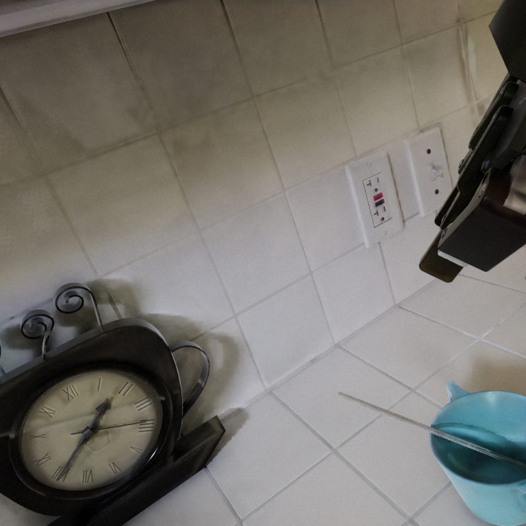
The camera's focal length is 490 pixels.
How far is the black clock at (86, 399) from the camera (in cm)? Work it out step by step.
True size ~ 19.7 cm
Edge pixels: (29, 509), (130, 317)
Apparent size = sqrt((130 - 29)**2 + (509 - 317)**2) = 217 px
Depth = focal length * true size / apparent size = 490 * 19.7 / 217 = 44.5 cm
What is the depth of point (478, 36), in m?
0.696
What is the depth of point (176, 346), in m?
0.504
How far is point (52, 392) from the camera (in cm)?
44.2
